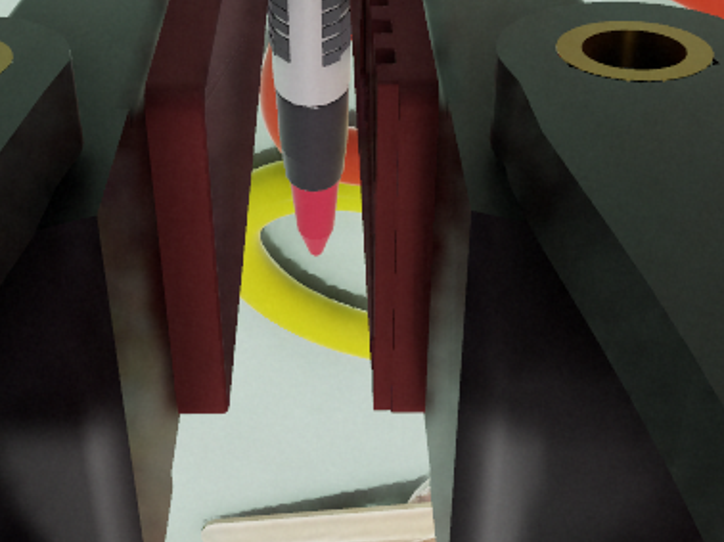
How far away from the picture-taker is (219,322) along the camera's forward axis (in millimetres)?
66

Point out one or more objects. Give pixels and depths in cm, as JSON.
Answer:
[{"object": "wooden craft stick", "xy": [341, 531], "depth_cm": 29.6}]

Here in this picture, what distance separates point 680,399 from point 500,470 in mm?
21

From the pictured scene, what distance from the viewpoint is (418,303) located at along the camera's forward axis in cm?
6.6

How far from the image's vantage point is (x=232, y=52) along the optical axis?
77 millimetres

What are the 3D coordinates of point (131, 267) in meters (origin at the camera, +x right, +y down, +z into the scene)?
(-0.011, 0.000, 0.054)

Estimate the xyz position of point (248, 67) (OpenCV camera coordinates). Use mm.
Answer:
(-9, -16, 93)

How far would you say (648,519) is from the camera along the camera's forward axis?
0.178 feet

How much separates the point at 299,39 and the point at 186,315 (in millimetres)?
72

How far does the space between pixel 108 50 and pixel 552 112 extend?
27mm

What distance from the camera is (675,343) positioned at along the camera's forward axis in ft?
0.106

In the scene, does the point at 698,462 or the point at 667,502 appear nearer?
the point at 698,462

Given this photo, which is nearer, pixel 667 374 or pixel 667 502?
pixel 667 374

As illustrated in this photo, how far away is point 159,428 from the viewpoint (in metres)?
0.062

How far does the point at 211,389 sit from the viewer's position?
69 mm

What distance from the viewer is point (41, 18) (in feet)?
0.211

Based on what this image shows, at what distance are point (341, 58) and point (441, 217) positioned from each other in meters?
0.081
